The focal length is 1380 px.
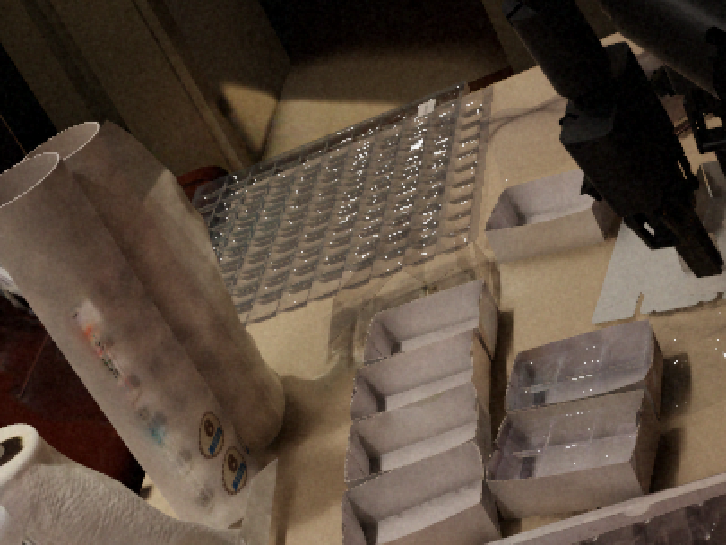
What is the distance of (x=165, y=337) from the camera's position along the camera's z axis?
3.984ft

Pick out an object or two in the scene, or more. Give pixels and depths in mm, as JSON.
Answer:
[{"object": "open white box", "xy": [427, 432], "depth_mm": 1234}, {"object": "tall white cylinder", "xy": [65, 262], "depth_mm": 1143}, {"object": "lined white box", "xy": [653, 384], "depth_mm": 1107}]

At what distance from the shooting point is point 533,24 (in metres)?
0.97

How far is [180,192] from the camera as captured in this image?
1327 millimetres

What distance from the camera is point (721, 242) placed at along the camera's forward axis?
4.195 feet

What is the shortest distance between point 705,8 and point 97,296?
1.894ft

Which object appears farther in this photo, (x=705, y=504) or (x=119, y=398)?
(x=119, y=398)

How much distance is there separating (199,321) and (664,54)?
0.59m

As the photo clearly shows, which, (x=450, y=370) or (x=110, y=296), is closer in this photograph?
(x=110, y=296)

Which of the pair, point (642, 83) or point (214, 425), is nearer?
point (642, 83)

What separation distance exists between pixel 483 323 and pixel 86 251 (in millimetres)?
375

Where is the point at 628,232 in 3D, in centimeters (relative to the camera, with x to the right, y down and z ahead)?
(26.3, -4.0, 137.2)

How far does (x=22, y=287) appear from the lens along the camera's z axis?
1.16m

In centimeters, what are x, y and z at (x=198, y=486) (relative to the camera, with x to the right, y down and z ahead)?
(-14.9, 19.3, 124.4)

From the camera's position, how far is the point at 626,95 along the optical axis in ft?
3.41

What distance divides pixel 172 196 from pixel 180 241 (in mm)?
43

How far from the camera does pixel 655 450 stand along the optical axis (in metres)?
1.07

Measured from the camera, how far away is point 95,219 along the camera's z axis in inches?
46.07
